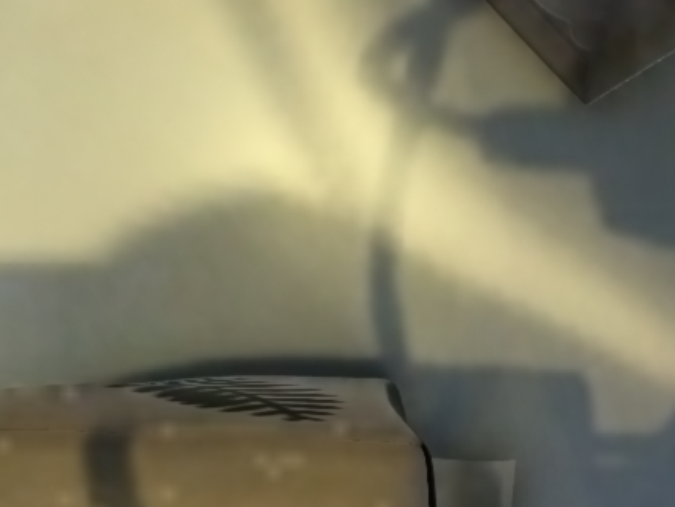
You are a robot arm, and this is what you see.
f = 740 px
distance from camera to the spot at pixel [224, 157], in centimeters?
Estimated at 18.0 centimeters.

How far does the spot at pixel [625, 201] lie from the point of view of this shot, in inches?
Somewhere near 7.4 inches.

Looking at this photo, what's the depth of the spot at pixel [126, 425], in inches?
Roughly 4.0 inches from the viewpoint.

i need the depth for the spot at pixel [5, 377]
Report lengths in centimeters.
Roughly 17.2 centimeters.

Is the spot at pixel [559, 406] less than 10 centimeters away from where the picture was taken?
nope

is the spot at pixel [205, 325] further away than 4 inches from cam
yep

